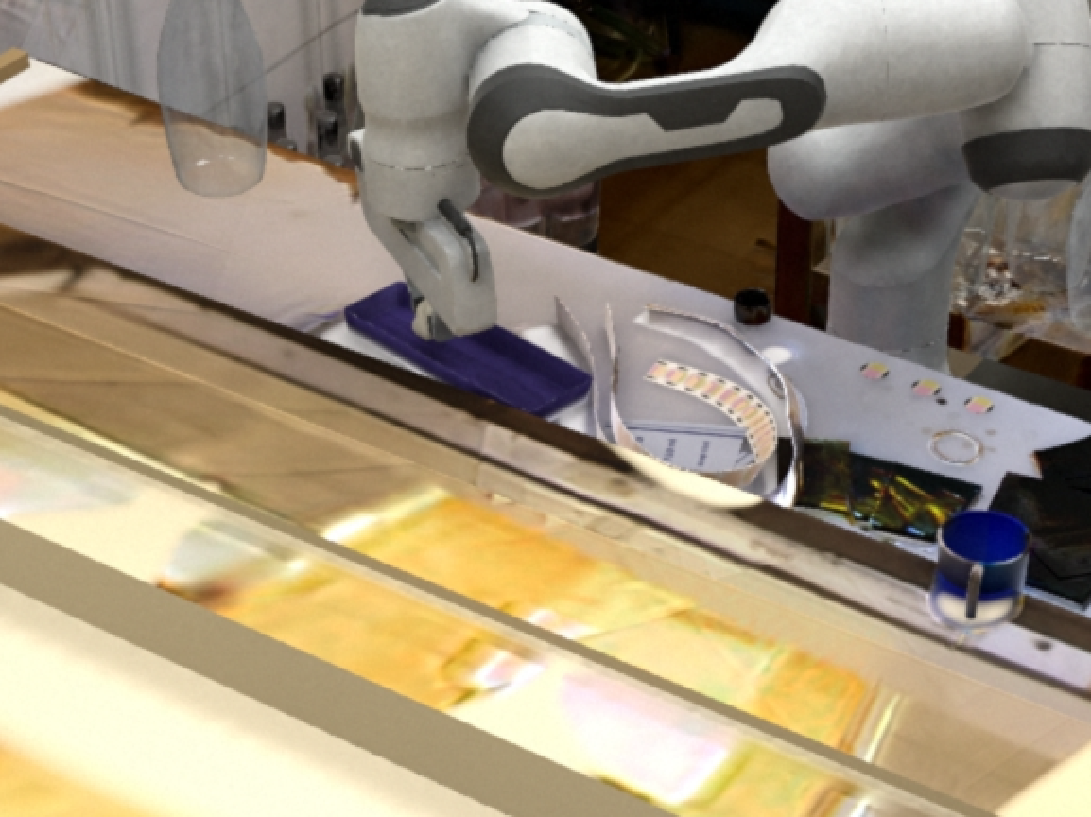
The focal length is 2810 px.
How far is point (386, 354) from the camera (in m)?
2.27
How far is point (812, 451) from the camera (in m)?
2.12
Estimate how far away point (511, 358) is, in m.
2.25
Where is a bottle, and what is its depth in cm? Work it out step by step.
Pixel: (231, 125)
Edge pixels: (159, 48), (259, 39)
Size in the image = √((259 − 159)² + (48 − 39)²) = 100 px
Physical size ≈ 8.7 cm
Depth = focal length × physical size / size in the image = 2810 × 8.7 / 100 = 244.5 cm
